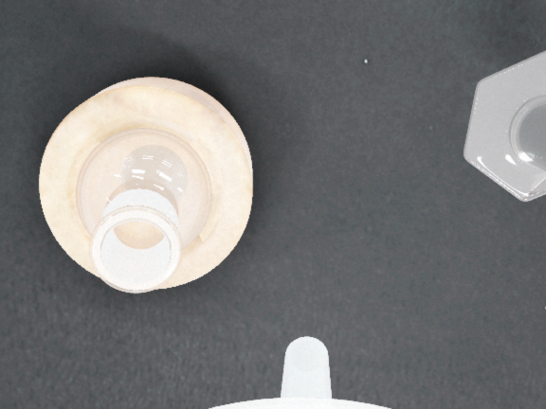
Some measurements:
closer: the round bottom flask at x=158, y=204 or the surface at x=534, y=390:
round bottom flask at x=158, y=204
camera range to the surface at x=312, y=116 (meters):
0.300
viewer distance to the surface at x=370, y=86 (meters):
0.297
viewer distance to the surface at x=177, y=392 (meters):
0.333
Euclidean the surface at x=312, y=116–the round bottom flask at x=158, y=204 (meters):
0.096
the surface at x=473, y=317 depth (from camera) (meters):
0.327
